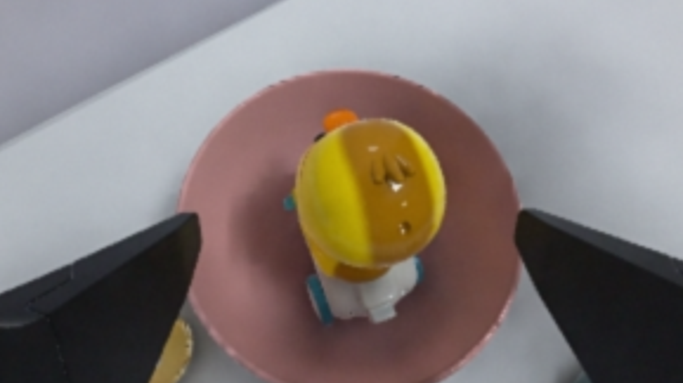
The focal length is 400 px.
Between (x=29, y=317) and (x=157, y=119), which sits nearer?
(x=29, y=317)

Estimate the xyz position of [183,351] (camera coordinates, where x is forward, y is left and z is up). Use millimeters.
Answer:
(211, 83, -82)

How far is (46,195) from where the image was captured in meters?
0.25

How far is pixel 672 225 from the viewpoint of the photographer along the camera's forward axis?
253mm

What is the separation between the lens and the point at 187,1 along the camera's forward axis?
0.879ft

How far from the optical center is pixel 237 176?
0.691 ft

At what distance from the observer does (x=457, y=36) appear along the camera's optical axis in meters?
0.31

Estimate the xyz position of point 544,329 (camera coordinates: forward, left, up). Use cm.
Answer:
(22.7, -11.0, -7.4)

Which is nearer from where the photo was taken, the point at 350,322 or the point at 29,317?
the point at 29,317

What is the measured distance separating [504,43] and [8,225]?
364 millimetres

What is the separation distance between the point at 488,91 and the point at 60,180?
29.8cm

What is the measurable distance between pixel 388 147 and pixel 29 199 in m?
0.25

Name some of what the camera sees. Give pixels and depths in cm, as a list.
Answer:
- yellow duck toy (367, 218): 11.7 cm

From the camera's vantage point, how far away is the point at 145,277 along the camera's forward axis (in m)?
0.08

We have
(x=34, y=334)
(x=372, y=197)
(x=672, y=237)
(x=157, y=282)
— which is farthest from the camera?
(x=672, y=237)

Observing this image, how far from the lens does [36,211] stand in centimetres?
24.2

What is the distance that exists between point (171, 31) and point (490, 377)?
0.986 ft

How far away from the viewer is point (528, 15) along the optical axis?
31.8 cm
